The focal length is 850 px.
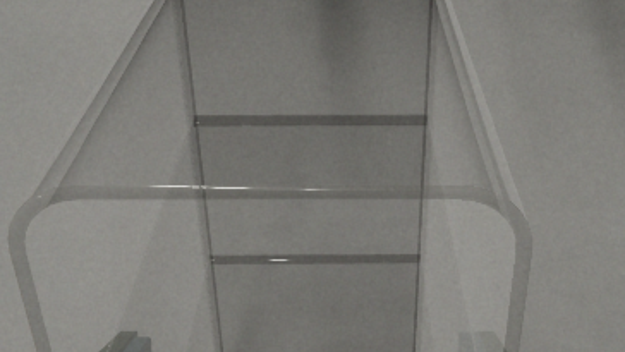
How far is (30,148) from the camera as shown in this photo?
0.287 m

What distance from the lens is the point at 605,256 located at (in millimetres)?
261

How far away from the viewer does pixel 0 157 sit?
0.938ft

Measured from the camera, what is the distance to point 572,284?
0.847 feet

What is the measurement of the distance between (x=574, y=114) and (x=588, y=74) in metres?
0.017

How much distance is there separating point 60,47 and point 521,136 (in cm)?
16.2

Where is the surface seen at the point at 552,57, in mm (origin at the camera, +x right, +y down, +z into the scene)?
(84, -41, 294)

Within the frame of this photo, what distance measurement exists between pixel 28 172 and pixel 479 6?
0.542 ft

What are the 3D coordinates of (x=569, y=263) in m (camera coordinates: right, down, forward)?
(0.080, 0.027, 0.261)

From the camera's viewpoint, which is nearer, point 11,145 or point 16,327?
point 16,327

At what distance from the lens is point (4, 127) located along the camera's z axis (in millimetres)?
290

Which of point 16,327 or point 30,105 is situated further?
point 30,105

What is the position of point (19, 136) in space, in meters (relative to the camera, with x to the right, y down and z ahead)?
(-0.097, -0.013, 0.289)

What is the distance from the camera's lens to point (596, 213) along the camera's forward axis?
0.268 m

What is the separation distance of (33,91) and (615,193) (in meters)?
0.197

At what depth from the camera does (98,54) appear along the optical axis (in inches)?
11.88

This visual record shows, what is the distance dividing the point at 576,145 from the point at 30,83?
0.186 metres

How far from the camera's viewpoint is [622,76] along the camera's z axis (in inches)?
11.39

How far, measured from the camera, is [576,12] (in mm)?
301

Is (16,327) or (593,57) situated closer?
(16,327)

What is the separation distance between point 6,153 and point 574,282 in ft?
0.615
